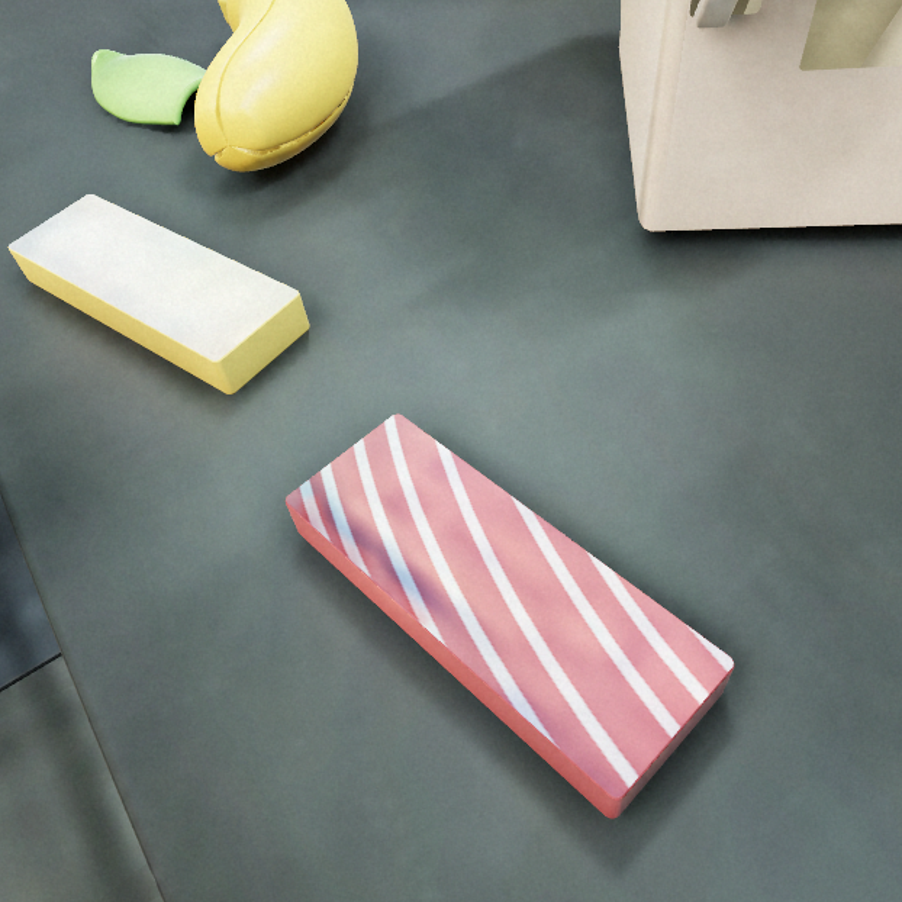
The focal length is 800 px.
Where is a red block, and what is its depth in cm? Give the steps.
Location: (511, 622)
Edge pixels: (350, 448), (678, 746)
Span in pixels = sqrt((678 - 350)**2 + (746 - 448)**2) = 443 px
True span ~ 7.6 cm
Distance from the camera = focal length * true span / span in pixels = 800 * 7.6 / 443 = 13.7 cm
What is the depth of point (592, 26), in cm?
26.4
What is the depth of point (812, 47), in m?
0.170
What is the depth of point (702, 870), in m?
0.113
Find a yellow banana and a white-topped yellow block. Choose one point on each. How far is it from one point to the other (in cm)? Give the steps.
Yellow banana: pixel (300, 77), depth ~ 20.9 cm
White-topped yellow block: pixel (244, 329), depth ~ 17.3 cm
Difference across the image ~ 7.3 cm
Depth difference = 20.9 - 17.3 = 3.6 cm
Straight-line distance = sqrt(difference across the image**2 + depth difference**2) = sqrt(7.3**2 + 3.6**2) = 8.1 cm
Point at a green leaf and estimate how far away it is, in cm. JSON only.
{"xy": [122, 93], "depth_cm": 25.0}
